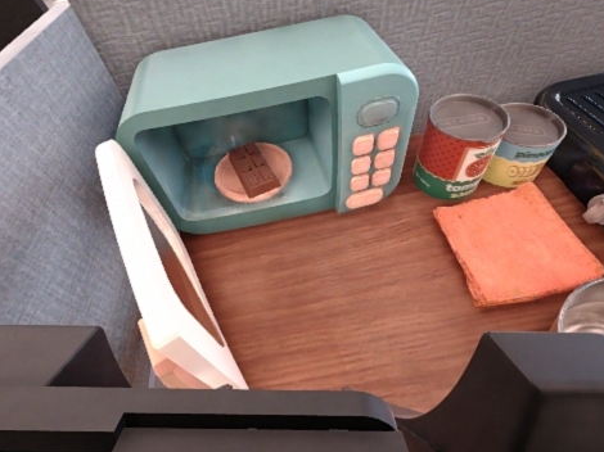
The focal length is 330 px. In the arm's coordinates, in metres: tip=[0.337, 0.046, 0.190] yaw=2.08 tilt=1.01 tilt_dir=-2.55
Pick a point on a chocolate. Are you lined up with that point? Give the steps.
Chocolate: pixel (247, 165)
Going straight down, the gripper lands at: (305, 419)
Error right in the image ≈ -0.050 m
Error up in the image ≈ 0.209 m
Image right, in the arm's axes = (cos(yaw), sin(yaw)) = (cos(2.08), sin(2.08)) = (-0.487, 0.873)
Image up, in the arm's axes = (-sin(yaw), cos(yaw)) = (-0.873, -0.487)
Move = error right × image right + error up × image up = -0.050 × (-0.487, 0.873) + 0.209 × (-0.873, -0.487) = (-0.158, -0.145) m
Target = tip + move = (0.337, 0.046) + (-0.158, -0.145) = (0.179, -0.099) m
Distance to move = √((-0.158)² + (-0.145)²) = 0.214 m
Lined up (within 0.02 m)? 0.214 ≥ 0.02, so no
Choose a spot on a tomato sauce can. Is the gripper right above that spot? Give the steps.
Tomato sauce can: pixel (446, 159)
Going straight down, the gripper lands at: (305, 419)
Error right in the image ≈ 0.136 m
Error up in the image ≈ 0.194 m
Image right, in the arm's axes = (cos(yaw), sin(yaw)) = (cos(2.08), sin(2.08)) = (-0.487, 0.873)
Image up, in the arm's axes = (-sin(yaw), cos(yaw)) = (-0.873, -0.487)
Move = error right × image right + error up × image up = 0.136 × (-0.487, 0.873) + 0.194 × (-0.873, -0.487) = (-0.236, 0.024) m
Target = tip + move = (0.337, 0.046) + (-0.236, 0.024) = (0.101, 0.070) m
Distance to move = √((-0.236)² + 0.024²) = 0.237 m
Lined up (within 0.02 m)? 0.237 ≥ 0.02, so no
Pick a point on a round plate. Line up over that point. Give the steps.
Round plate: pixel (222, 172)
Going straight down, the gripper lands at: (305, 419)
Error right in the image ≈ -0.081 m
Error up in the image ≈ 0.217 m
Image right, in the arm's axes = (cos(yaw), sin(yaw)) = (cos(2.08), sin(2.08)) = (-0.487, 0.873)
Image up, in the arm's axes = (-sin(yaw), cos(yaw)) = (-0.873, -0.487)
Move = error right × image right + error up × image up = -0.081 × (-0.487, 0.873) + 0.217 × (-0.873, -0.487) = (-0.150, -0.176) m
Target = tip + move = (0.337, 0.046) + (-0.150, -0.176) = (0.187, -0.130) m
Distance to move = √((-0.150)² + (-0.176)²) = 0.231 m
Lined up already (within 0.02 m)? 0.231 ≥ 0.02, so no
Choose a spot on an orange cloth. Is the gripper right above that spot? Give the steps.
Orange cloth: pixel (535, 244)
Going straight down, the gripper lands at: (305, 419)
Error right in the image ≈ 0.203 m
Error up in the image ≈ 0.127 m
Image right, in the arm's axes = (cos(yaw), sin(yaw)) = (cos(2.08), sin(2.08)) = (-0.487, 0.873)
Image up, in the arm's axes = (-sin(yaw), cos(yaw)) = (-0.873, -0.487)
Move = error right × image right + error up × image up = 0.203 × (-0.487, 0.873) + 0.127 × (-0.873, -0.487) = (-0.210, 0.115) m
Target = tip + move = (0.337, 0.046) + (-0.210, 0.115) = (0.127, 0.161) m
Distance to move = √((-0.210)² + 0.115²) = 0.239 m
Lined up (within 0.02 m)? 0.239 ≥ 0.02, so no
